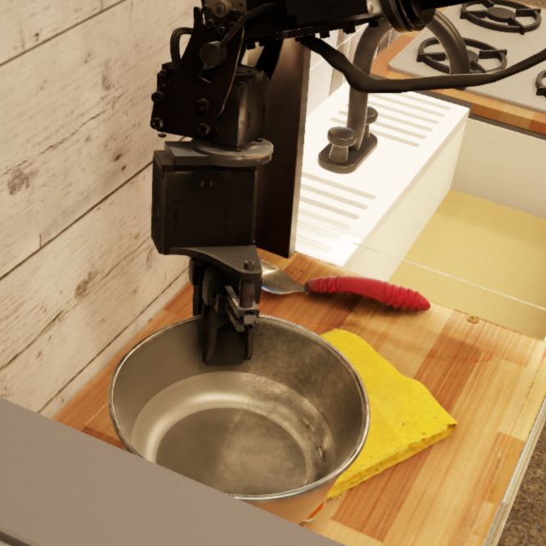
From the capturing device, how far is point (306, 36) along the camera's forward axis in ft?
1.396

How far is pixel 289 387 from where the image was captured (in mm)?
515

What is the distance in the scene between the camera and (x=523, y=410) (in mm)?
624

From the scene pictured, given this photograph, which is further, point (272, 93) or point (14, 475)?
point (272, 93)

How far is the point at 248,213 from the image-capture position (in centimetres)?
47.3

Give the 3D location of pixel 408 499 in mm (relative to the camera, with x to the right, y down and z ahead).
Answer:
(74, 123, 553)

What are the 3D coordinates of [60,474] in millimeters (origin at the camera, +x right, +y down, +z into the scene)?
(-45, 43, 214)

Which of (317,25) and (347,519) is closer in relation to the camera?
(317,25)

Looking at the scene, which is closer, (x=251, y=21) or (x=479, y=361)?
(x=251, y=21)

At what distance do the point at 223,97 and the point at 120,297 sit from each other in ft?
0.640

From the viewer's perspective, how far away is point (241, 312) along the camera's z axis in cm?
45.3

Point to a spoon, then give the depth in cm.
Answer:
(376, 287), 68.8 cm

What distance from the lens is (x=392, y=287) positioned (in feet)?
2.270

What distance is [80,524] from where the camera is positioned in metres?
0.205

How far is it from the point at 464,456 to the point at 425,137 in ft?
1.305

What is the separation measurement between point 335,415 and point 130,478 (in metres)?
0.286

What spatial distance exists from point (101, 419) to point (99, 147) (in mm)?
159

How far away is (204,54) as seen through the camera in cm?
43.4
